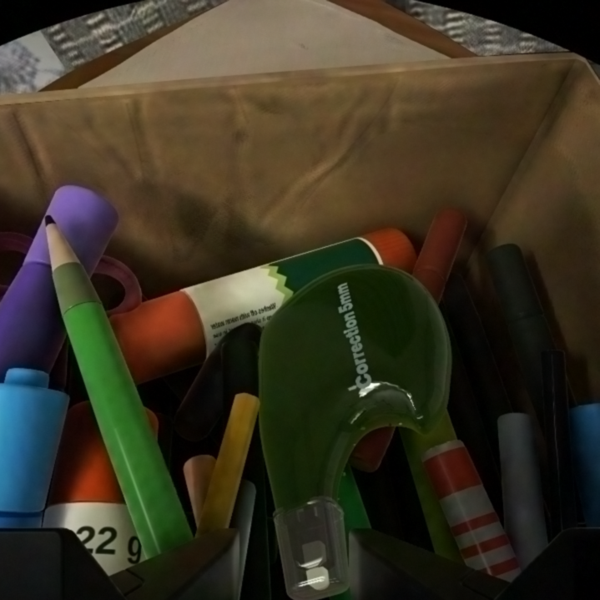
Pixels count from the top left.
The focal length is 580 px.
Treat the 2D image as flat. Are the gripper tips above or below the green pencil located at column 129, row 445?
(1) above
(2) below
2
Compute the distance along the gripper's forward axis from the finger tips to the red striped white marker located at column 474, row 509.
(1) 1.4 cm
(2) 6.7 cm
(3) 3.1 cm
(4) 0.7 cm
3
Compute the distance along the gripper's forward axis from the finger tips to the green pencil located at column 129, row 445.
0.6 cm
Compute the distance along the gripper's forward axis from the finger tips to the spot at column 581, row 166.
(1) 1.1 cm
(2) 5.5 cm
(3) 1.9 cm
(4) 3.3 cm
2
